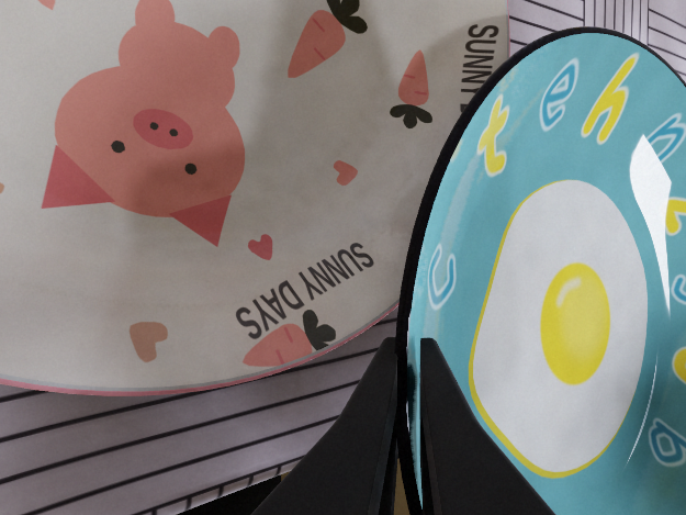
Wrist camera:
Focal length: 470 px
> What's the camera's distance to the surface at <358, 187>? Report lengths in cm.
15.8 centimeters
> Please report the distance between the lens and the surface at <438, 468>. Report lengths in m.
0.061 meters
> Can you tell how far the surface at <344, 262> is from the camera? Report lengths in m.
0.149 meters
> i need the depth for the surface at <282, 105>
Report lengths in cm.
14.8 centimeters
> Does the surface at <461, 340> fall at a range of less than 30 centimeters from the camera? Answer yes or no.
yes
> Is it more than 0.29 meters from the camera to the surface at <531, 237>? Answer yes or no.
no
